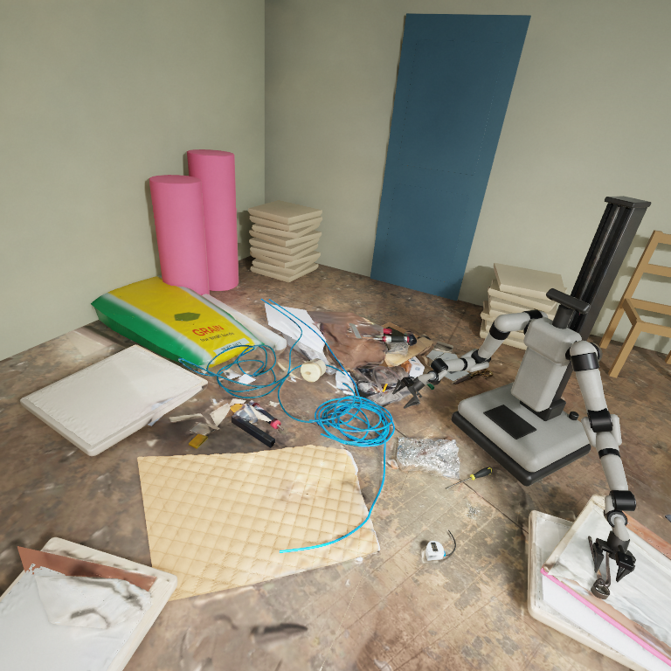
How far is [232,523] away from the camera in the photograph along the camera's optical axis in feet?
5.167

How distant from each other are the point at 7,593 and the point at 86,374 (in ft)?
3.815

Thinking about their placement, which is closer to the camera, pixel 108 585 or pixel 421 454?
pixel 108 585

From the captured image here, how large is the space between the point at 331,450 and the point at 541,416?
103.5cm

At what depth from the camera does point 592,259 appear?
166.1 cm

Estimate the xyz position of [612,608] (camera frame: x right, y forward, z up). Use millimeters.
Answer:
(874, 1287, -863)

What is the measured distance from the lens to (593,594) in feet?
4.311

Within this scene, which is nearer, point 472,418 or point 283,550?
point 283,550

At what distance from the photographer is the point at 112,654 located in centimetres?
113.1

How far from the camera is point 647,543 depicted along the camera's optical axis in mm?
1495

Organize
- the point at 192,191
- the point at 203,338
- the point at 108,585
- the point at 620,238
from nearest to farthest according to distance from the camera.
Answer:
the point at 108,585 → the point at 620,238 → the point at 203,338 → the point at 192,191

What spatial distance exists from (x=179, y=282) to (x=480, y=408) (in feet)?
7.346

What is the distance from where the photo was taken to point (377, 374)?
2.454 meters

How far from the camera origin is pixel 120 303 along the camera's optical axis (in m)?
2.719

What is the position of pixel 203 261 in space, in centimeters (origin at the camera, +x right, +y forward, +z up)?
(-99.0, 304.7, 55.2)

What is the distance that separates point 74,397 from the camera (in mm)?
2032

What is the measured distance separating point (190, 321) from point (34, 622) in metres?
1.711
